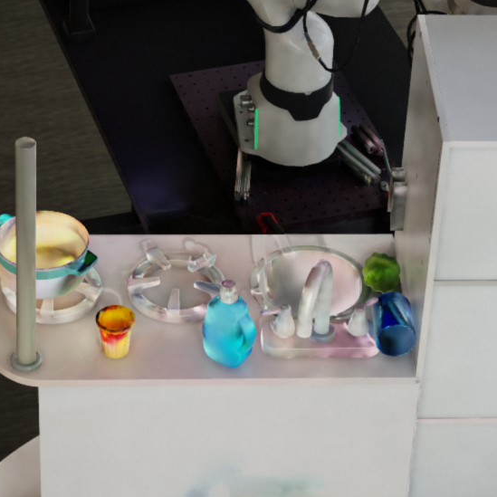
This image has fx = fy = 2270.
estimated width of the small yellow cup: 0.04 m
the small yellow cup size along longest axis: 0.07 m
